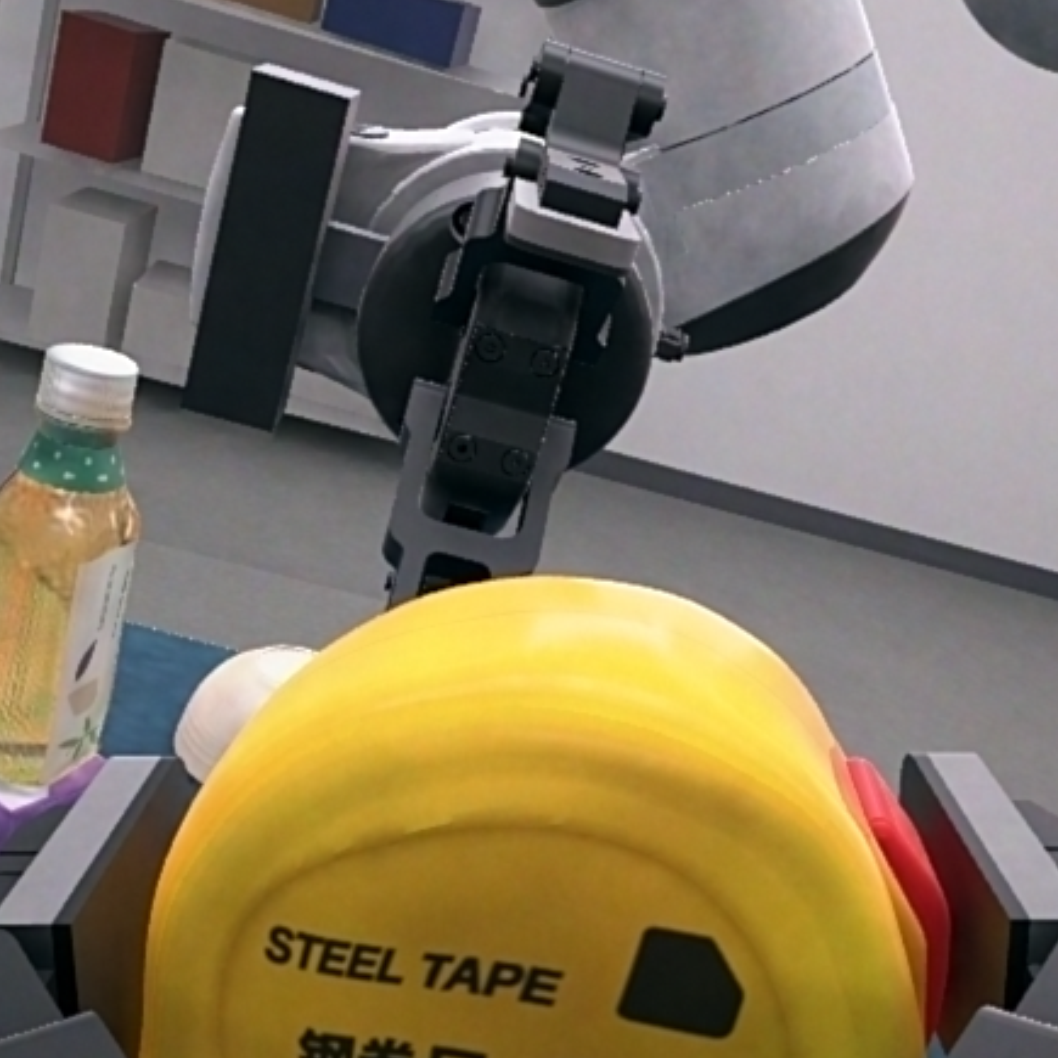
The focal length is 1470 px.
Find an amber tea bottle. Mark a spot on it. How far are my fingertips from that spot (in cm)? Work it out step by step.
Where the fingertips would meet: at (544, 832), depth ≈ 15.6 cm
Amber tea bottle: at (37, 550), depth ≈ 63.9 cm
Ahead = object depth − fingertip depth = 63.9 − 15.6 = 48.3 cm
Right of the fingertips ≈ -22.7 cm
Down from the fingertips ≈ -2.5 cm
Straight-line distance = √(ahead² + right² + down²) = √(48.3² + (-22.7)² + (-2.5)²) = 53.4 cm
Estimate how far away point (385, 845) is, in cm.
11.8
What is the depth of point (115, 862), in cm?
12.7
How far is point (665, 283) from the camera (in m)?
0.47
